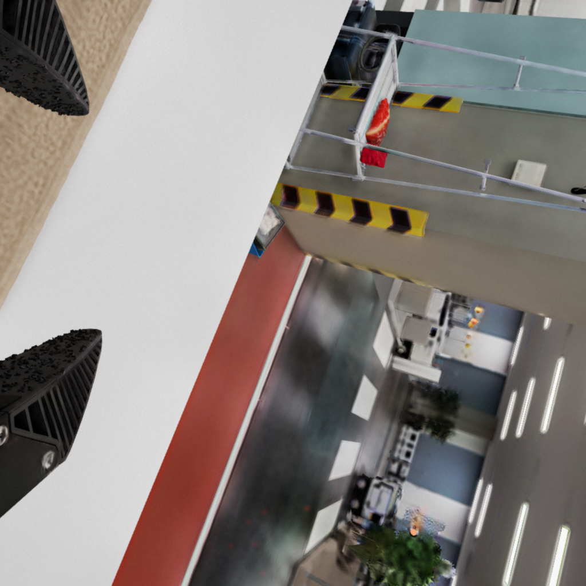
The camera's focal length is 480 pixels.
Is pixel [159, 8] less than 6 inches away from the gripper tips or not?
No.

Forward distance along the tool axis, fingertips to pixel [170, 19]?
8.7 inches.

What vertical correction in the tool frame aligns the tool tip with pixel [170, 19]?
Up by 6.6 inches.

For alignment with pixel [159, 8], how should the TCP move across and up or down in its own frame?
Left by 1.6 inches and up by 6.7 inches.

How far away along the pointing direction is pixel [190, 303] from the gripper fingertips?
12.9 inches.

